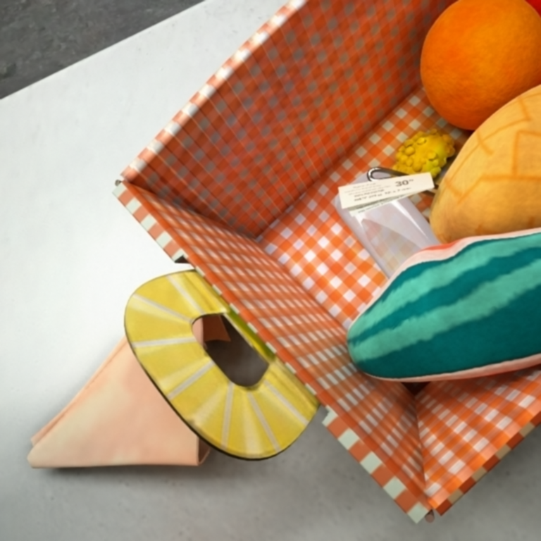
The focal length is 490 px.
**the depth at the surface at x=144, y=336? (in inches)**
6.8 inches

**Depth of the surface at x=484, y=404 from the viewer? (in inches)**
7.4 inches

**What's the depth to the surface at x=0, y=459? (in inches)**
12.1 inches

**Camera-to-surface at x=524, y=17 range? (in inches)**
8.6 inches

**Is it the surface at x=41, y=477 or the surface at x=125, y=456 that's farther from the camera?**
the surface at x=41, y=477

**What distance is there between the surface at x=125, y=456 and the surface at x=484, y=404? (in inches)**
6.7 inches

